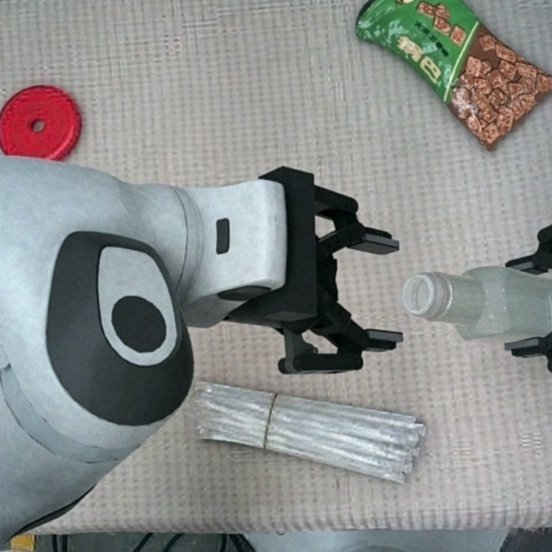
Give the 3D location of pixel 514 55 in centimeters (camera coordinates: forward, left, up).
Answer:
(98.6, -25.4, 23.5)

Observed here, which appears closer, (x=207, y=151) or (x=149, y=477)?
(x=149, y=477)

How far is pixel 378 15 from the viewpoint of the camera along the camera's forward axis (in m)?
1.018

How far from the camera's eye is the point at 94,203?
1.698 ft

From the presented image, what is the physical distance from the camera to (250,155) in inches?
39.94

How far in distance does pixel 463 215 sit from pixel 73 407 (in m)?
0.605

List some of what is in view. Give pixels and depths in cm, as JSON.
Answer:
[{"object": "red round disc", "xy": [9, 119], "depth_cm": 105.1}]

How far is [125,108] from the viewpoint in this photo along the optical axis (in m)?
1.046

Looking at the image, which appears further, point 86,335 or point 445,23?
point 445,23

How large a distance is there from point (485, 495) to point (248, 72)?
52.0 centimetres

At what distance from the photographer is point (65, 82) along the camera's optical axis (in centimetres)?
106.3

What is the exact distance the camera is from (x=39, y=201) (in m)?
0.498

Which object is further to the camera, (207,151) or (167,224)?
(207,151)

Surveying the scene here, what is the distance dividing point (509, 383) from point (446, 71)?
33.4 cm

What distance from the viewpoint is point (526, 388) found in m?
0.922

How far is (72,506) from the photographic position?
1.851 feet

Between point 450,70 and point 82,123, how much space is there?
1.352 feet

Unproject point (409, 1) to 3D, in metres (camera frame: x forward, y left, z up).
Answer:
(1.014, -0.146, 0.300)
